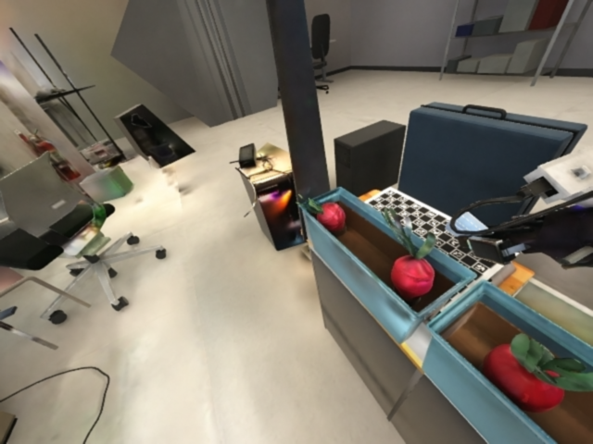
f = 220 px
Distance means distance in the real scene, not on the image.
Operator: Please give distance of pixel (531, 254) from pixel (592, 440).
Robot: 1213 mm.
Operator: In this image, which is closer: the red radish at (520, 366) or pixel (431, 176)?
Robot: The red radish at (520, 366).
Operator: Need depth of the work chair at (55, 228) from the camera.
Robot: 1128 mm.
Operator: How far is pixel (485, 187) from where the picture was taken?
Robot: 867 mm.
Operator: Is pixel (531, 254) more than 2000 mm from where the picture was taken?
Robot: No.
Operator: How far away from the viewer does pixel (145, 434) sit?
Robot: 785 mm.
